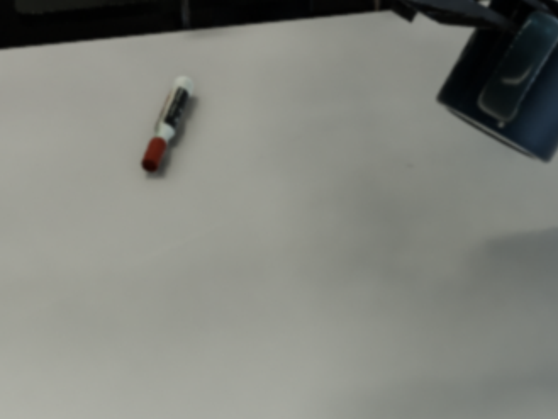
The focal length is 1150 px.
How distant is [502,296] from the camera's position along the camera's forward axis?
0.864 meters

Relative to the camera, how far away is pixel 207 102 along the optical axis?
1.052 metres

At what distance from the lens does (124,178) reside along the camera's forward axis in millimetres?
972

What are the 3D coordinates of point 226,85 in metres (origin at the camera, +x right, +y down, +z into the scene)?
(-0.049, -0.114, 1.072)

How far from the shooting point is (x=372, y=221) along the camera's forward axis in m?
0.928

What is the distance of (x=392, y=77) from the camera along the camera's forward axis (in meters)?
1.077

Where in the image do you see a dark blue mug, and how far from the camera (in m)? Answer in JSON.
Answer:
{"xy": [502, 90], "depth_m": 0.770}

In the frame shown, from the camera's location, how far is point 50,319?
0.849 m

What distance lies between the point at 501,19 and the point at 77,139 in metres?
0.406

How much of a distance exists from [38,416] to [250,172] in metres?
0.299

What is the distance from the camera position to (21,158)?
99.5 centimetres

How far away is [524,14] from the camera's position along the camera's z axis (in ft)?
2.635

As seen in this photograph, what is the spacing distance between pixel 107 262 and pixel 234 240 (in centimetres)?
10.2

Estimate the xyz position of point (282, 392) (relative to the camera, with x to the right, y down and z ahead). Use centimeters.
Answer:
(0.2, 12.7, 79.5)

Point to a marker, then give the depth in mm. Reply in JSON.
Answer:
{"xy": [167, 128], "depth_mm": 998}
